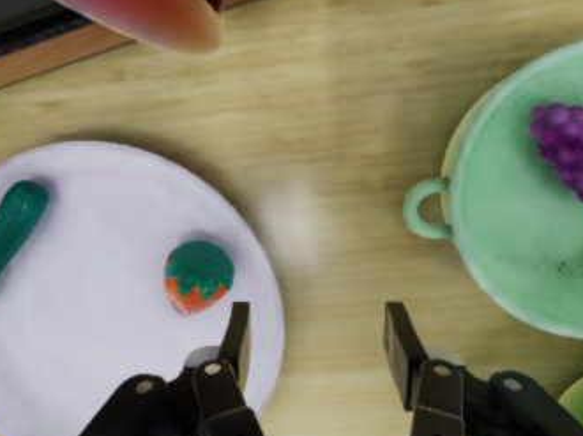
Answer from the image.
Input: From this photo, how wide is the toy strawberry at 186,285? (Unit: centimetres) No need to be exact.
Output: 5 centimetres
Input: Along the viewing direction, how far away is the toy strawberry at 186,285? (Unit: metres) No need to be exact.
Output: 0.23 metres
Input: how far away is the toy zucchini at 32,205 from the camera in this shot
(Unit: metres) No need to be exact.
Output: 0.25 metres
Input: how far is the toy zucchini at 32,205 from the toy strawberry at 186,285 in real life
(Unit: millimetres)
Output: 117 millimetres
